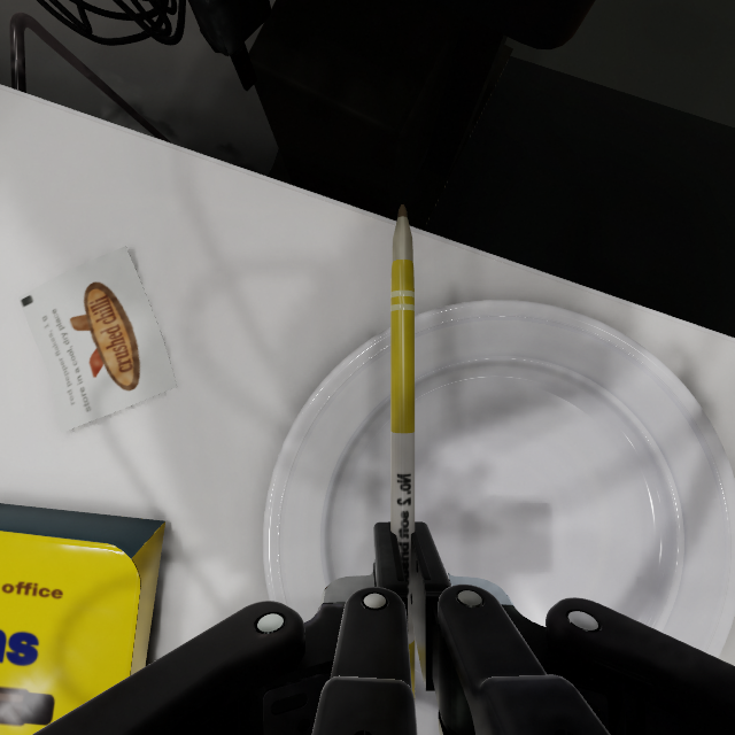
How far is the pepper packet at 118,334 from where the picture was taken?
1. 147 mm
2. 17 mm
3. 72 mm
4. 35 mm
1

The pepper packet at 118,334 and the yellow writing utensil at 399,264: distance?
1. 223 mm
2. 124 mm
3. 401 mm
4. 720 mm
2

Can you tell me which is farther away, the spot at 353,232 or the yellow writing utensil at 399,264?
1. the yellow writing utensil at 399,264
2. the spot at 353,232
2

